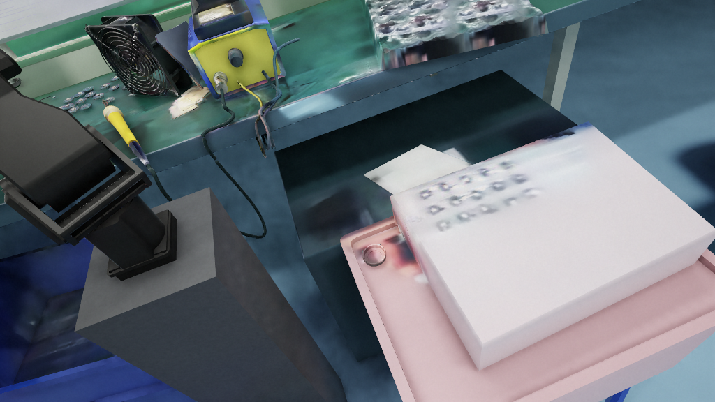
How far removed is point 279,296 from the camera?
62.8 centimetres

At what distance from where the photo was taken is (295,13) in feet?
2.634

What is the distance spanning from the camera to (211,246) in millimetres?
399

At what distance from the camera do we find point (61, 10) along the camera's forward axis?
0.918m

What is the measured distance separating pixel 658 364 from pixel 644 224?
0.245 metres

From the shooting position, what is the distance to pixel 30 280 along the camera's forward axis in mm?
1084

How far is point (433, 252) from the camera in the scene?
1.629 ft

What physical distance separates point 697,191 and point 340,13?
4.012ft

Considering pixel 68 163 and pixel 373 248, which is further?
pixel 373 248

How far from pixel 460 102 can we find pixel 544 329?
22.40 inches

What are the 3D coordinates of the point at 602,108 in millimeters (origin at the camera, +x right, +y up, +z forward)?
(984, 371, 1510)

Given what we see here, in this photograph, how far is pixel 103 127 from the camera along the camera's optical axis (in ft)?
2.038

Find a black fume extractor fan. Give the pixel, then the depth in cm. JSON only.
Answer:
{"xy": [129, 56], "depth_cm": 61.4}

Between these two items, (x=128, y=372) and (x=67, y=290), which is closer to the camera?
(x=128, y=372)

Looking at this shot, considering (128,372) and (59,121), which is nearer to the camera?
(59,121)

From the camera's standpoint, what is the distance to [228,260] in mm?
429

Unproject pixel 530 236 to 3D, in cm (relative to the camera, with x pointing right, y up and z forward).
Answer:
(22.3, -4.5, 48.6)

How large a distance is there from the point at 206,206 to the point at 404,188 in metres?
0.385

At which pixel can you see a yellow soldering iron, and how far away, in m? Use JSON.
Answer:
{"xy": [116, 115], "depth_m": 0.595}
